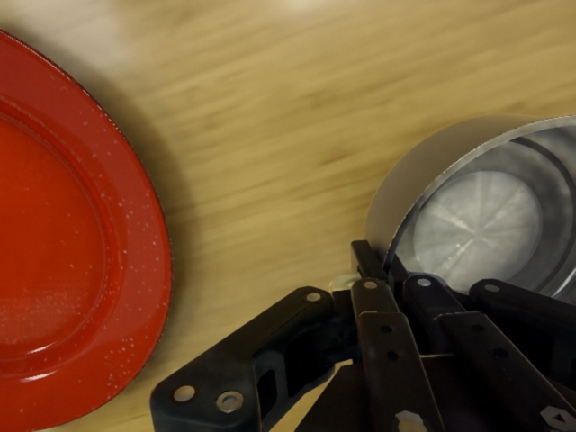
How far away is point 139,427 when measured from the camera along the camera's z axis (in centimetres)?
28.5

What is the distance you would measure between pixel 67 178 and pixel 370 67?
182 mm

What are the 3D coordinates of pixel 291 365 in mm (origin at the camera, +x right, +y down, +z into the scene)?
(1, 46, 120)

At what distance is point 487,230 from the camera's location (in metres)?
0.189

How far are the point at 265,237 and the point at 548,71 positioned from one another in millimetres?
180

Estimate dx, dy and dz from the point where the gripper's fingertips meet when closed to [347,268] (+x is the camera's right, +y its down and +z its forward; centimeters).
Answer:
(0.3, 1.4, 7.7)

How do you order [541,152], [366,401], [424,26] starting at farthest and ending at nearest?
[424,26]
[541,152]
[366,401]

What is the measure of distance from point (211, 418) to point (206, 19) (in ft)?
0.622

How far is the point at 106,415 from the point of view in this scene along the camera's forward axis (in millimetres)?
281

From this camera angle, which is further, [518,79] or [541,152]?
[518,79]

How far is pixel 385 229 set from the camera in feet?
0.488

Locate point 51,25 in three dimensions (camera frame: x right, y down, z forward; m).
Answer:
(-0.122, -0.098, 0.201)

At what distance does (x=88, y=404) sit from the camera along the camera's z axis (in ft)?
0.817

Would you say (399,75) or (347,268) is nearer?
(399,75)

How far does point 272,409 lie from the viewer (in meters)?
0.102

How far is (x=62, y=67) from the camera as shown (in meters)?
0.208

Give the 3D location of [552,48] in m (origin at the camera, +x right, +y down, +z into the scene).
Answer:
(0.138, -0.088, 0.205)

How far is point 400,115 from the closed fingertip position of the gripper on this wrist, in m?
0.093

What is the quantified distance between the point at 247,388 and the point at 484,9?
213 millimetres

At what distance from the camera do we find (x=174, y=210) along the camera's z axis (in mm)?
233

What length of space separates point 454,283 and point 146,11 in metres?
0.209

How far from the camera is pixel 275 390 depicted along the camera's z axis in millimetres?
102

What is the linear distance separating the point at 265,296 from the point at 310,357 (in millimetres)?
137

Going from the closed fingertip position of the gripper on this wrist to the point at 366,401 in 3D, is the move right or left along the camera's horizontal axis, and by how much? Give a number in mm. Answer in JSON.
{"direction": "left", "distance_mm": 18}

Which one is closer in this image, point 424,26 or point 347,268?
point 424,26

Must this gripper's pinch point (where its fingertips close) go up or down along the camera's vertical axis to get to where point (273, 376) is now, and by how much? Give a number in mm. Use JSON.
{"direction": "down", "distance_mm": 22}

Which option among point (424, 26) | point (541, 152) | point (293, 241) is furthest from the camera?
point (293, 241)
